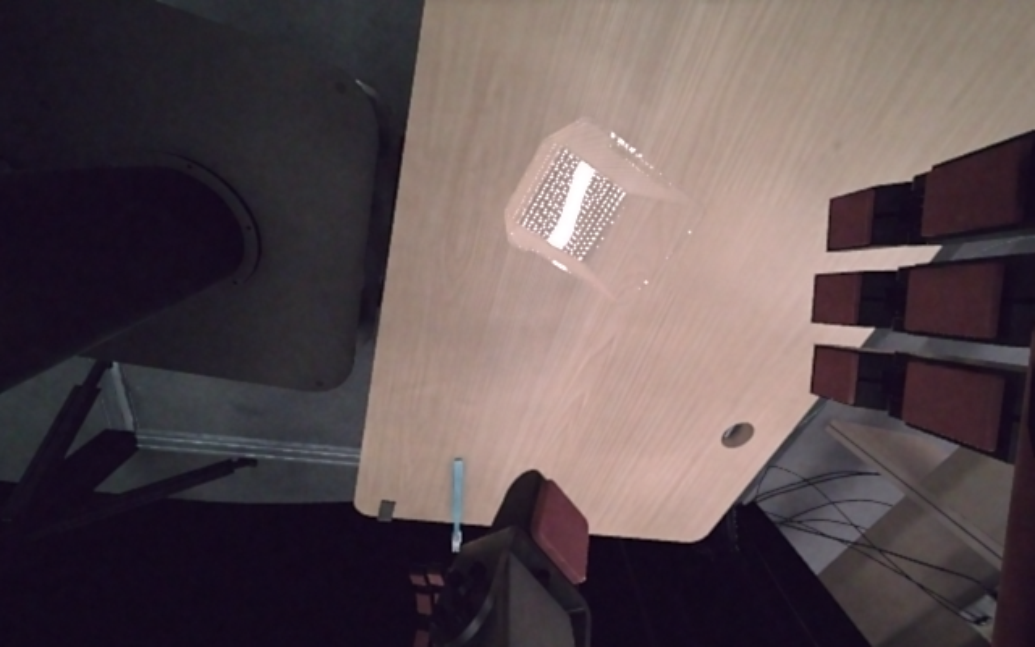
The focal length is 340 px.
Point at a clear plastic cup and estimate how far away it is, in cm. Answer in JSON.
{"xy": [602, 204], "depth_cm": 33.3}
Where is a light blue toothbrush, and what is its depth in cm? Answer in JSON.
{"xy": [455, 505], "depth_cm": 49.7}
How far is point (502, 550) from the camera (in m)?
0.083
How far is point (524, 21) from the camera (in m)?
0.267
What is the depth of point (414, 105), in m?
0.283
